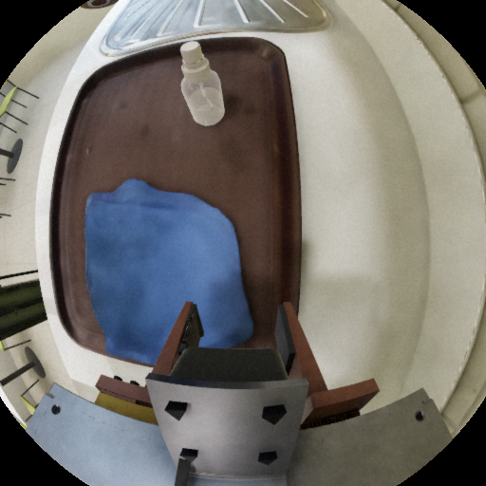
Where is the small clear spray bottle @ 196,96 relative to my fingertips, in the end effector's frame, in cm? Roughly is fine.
4 centimeters to the left / 15 centimeters up / 8 centimeters forward

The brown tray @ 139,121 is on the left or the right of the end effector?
Left

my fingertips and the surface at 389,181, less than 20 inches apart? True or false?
True

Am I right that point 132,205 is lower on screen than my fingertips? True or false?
False

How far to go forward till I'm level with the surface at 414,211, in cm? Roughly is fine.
10 centimeters

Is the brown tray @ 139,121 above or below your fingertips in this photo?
Above

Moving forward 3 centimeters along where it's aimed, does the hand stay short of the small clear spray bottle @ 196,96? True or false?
True

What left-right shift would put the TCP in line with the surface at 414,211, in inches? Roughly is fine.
9 inches to the right

